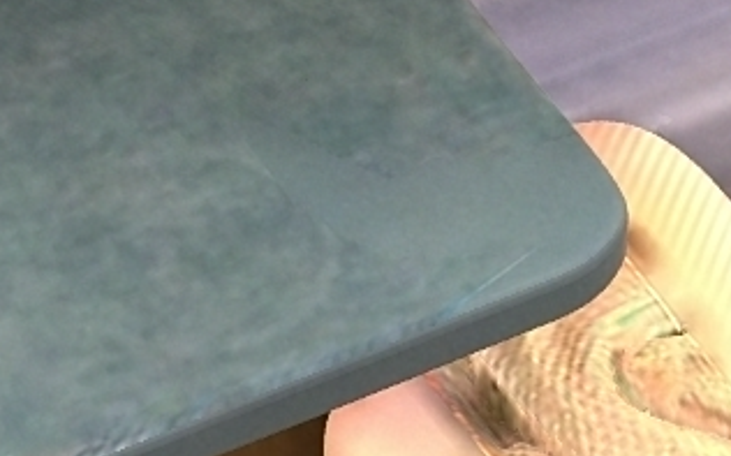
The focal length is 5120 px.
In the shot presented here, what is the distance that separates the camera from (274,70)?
85.46 inches

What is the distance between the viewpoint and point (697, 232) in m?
2.552

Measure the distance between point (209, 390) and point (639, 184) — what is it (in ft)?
1.909

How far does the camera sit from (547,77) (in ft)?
8.768

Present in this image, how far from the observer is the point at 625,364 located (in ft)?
8.134

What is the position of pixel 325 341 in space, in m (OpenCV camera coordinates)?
(-0.016, 0.045, 2.057)

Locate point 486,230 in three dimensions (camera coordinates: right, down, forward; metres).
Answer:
(0.050, 0.001, 2.102)

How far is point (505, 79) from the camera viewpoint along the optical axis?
2.166 metres

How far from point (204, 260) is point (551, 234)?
0.143 metres

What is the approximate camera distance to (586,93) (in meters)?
2.649

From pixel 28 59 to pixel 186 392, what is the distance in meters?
0.208

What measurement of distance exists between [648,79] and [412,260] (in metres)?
0.588

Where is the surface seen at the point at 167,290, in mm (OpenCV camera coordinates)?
(-80, 25, 2078)

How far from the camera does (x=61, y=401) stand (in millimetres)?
2034

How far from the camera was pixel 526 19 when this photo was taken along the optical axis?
272.0 cm

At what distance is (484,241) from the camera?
209.7 centimetres
